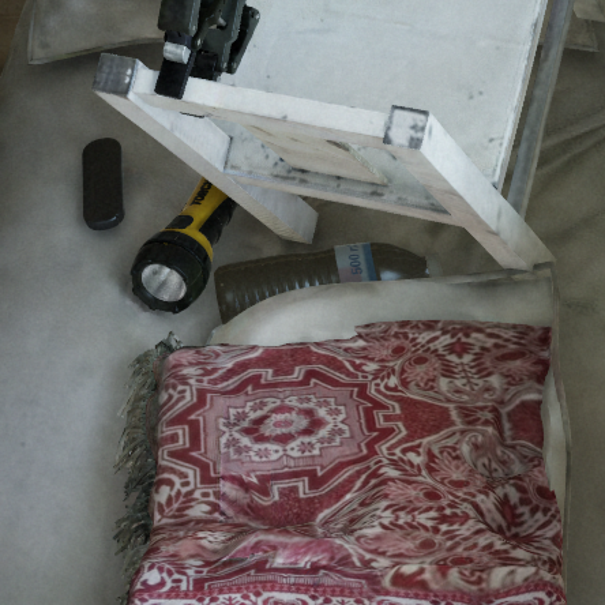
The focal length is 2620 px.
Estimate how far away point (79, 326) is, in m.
2.33
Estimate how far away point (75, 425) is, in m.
2.27
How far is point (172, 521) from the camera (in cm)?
210.3
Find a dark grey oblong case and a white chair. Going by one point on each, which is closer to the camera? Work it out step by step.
Dark grey oblong case: pixel (102, 195), depth ≈ 241.6 cm
White chair: pixel (435, 52), depth ≈ 217.2 cm
Depths: 217.2 < 241.6
Closer: white chair
